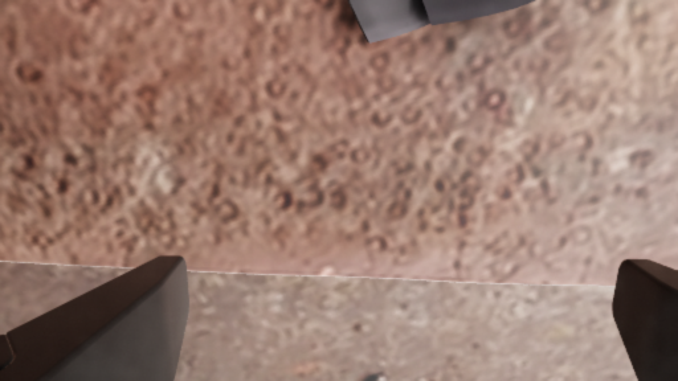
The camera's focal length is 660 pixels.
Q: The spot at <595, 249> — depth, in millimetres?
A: Around 137mm
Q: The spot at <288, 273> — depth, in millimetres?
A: Around 138mm
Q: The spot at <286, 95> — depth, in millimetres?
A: Around 124mm
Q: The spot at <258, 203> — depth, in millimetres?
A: Around 132mm
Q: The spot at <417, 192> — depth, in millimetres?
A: Around 131mm
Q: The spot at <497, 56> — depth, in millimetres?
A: Around 122mm
